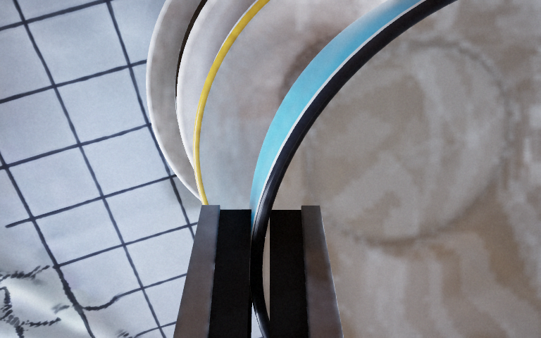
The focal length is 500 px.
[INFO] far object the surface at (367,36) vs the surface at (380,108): the surface at (380,108)
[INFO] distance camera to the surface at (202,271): 11 cm
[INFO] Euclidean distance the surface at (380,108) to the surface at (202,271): 10 cm
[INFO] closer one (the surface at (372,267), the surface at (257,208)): the surface at (257,208)
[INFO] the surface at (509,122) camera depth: 19 cm
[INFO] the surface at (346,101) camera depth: 17 cm
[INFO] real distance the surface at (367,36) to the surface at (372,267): 11 cm
